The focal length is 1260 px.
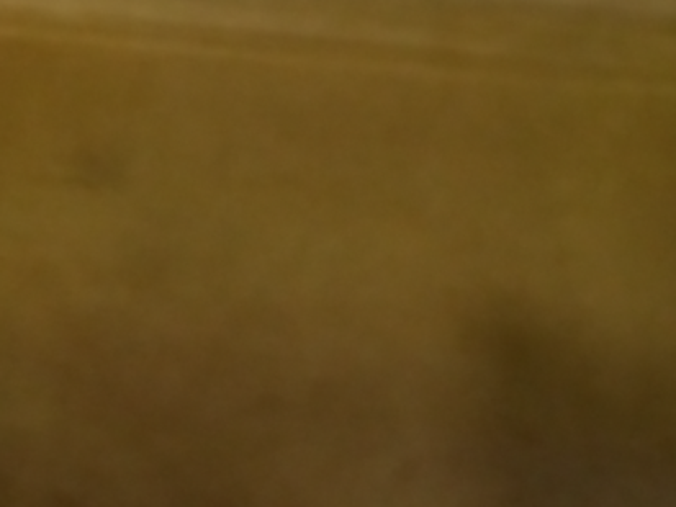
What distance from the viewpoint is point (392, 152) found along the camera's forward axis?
20.6 cm

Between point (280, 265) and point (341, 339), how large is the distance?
0.062 feet

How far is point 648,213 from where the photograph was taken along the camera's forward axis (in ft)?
0.676

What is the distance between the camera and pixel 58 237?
0.734 feet

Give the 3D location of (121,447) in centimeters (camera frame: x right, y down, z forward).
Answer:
(-4.3, 3.9, 25.1)

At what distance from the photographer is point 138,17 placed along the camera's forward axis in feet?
0.650

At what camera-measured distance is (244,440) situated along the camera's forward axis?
0.806 feet

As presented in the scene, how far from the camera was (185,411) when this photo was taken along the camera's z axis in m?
0.243

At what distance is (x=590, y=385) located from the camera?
0.747ft

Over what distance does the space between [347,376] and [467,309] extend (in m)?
0.027

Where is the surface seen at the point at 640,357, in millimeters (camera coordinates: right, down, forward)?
(54, 19, 223)

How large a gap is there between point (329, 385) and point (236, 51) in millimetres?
68

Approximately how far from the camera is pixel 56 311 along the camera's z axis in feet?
0.765

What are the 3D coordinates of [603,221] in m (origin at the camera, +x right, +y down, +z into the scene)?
(0.044, -0.005, 0.208)

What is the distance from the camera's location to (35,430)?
0.824ft

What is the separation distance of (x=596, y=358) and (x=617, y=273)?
0.019m
